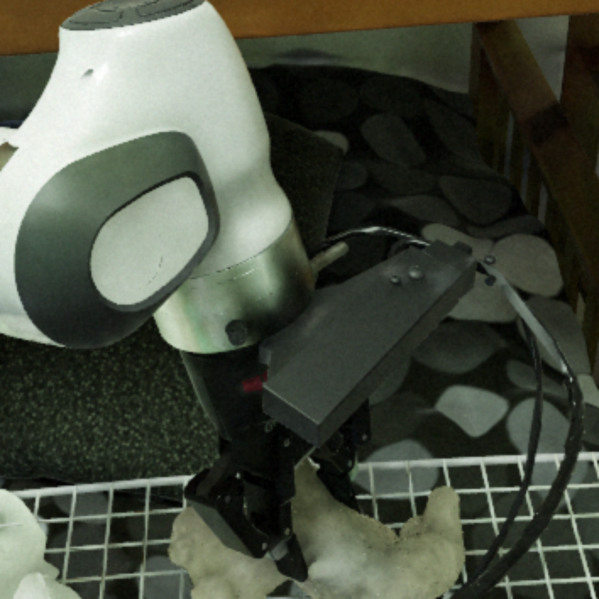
Based on this photo, what's the distance between the surface at [577, 332] and the surface at [415, 119]?
A: 1.95 m B: 1.28 m C: 0.84 m D: 0.55 m
Answer: D
Based on this photo, what's the distance between the surface at [327, 295] and the surface at [418, 156]?
A: 6.17 m B: 1.28 m C: 2.81 m D: 13.51 m
Answer: B
Based on this photo, what's the distance between the surface at [163, 349] and the surface at [359, 459]?
A: 0.11 m B: 0.05 m C: 0.25 m
Answer: C
Guess how far the surface at [418, 156] is from the lens.
A: 1.91 m B: 3.88 m C: 7.87 m
Answer: A
Guess how far the surface at [415, 119] is from the lens.
A: 1.96 m B: 7.79 m C: 3.91 m
Answer: A
Estimate the camera's range to the surface at [500, 244].
A: 1.14 m B: 1.64 m
Answer: B
How far does the camera sit from the surface at [577, 332]?
A: 1.54 m B: 6.58 m C: 3.19 m D: 0.75 m
Answer: A
